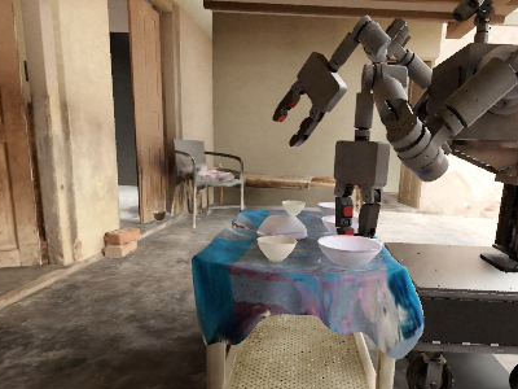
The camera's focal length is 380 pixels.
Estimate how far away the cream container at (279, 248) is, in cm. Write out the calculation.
True size ≈ 7.7 cm
Edges: (260, 248), (292, 248)
Apparent size = 292 - 260 = 32 px
Depth = focal length · true size / apparent size = 380 · 7.7 / 32 = 91.4 cm
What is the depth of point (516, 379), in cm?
115.0
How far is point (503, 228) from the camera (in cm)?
128.2
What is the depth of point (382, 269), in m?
0.863
